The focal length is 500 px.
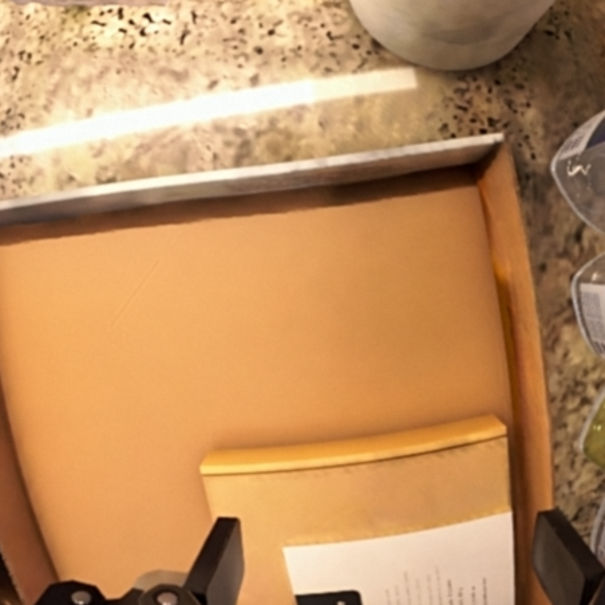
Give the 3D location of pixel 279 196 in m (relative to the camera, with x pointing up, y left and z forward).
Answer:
(0.057, 0.013, 0.267)

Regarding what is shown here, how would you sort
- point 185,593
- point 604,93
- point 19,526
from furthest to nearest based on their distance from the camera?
point 19,526, point 604,93, point 185,593

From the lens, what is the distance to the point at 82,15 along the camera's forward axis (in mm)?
266

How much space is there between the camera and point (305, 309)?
27.3cm

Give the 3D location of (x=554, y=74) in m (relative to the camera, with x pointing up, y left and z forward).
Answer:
(0.134, -0.154, 0.255)

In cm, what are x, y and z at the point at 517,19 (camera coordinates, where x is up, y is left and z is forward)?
(12.8, -10.0, 19.0)

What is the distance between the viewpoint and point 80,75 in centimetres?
27.0

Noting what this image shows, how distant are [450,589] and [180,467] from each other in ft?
0.56

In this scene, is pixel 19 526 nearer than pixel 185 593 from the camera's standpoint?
No

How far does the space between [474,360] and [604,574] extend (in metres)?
0.18

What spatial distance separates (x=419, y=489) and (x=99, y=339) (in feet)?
0.64

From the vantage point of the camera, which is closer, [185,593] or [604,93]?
[185,593]

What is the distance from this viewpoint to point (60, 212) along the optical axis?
260 millimetres

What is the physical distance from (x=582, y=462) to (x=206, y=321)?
0.807 feet

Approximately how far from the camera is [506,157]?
22.4 centimetres

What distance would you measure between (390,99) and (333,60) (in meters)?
0.04

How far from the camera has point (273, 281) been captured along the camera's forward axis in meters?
0.27

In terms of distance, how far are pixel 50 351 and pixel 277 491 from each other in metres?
0.15

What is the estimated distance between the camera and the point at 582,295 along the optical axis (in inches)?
9.77

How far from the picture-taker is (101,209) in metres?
0.26

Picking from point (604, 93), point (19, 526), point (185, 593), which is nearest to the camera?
point (185, 593)

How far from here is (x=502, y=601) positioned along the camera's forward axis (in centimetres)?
26.1

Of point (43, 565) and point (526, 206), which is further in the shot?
point (43, 565)
